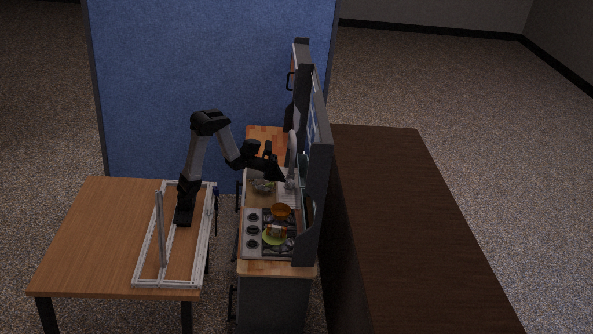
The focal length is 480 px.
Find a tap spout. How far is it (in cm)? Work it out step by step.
Position in the image: (292, 140)
Opposite edges: (291, 129), (291, 174)
Span in pixels = 174 - 129 = 45 px
Actual span ≈ 20.0 cm
Depth = focal length × actual span / span in pixels = 480 × 20.0 / 45 = 213.3 cm
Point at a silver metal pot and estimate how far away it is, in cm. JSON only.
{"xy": [259, 182], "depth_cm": 233.6}
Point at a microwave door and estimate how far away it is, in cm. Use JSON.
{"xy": [292, 73], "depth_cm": 210.8}
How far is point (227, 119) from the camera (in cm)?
180.2
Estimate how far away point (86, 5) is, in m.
2.27
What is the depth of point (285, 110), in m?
2.53
